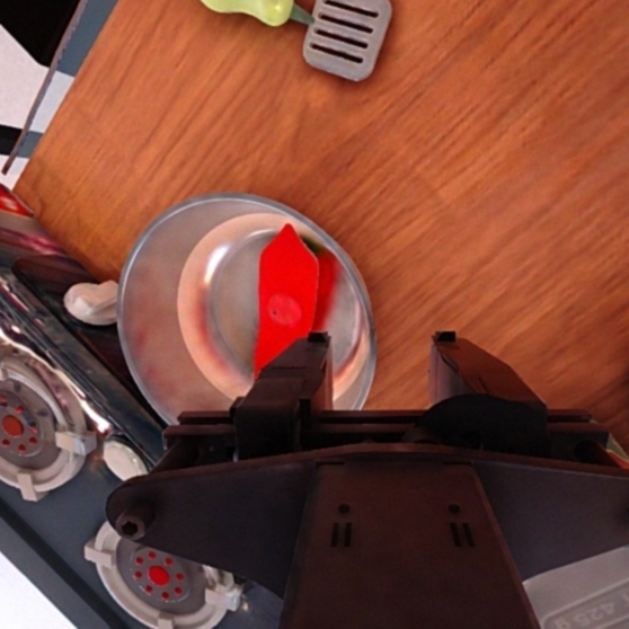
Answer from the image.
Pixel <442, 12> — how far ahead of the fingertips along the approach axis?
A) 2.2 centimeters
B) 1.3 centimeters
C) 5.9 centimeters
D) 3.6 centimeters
C)

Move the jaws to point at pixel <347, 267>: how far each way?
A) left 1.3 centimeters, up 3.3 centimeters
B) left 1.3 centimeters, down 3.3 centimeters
A)

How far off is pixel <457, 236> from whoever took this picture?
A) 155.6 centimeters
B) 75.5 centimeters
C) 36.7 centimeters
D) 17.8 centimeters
D)

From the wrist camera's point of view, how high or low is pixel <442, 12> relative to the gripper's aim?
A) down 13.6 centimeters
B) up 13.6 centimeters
B)

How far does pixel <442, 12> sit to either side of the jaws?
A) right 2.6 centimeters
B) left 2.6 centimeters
A)

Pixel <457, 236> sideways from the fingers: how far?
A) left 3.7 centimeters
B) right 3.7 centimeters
B)

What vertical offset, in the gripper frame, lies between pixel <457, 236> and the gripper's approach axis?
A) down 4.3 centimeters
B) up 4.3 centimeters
B)

